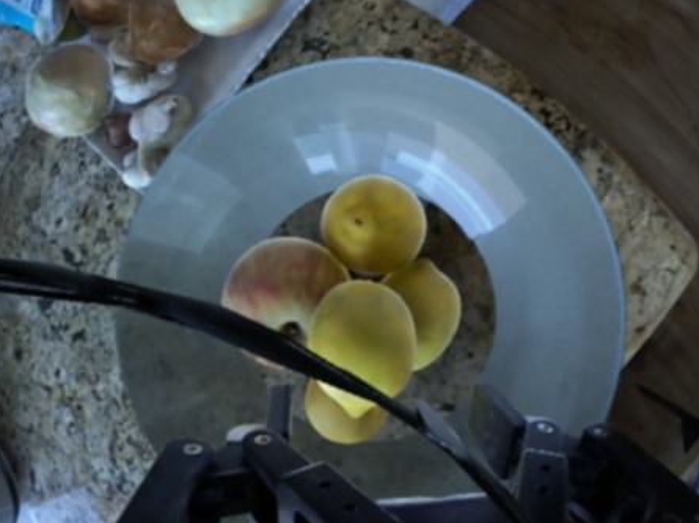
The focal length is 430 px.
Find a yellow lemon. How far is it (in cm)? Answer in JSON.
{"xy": [355, 222], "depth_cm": 22.4}
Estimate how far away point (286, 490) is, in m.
0.09
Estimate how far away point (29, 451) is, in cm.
46.3
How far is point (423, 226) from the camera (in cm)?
23.5
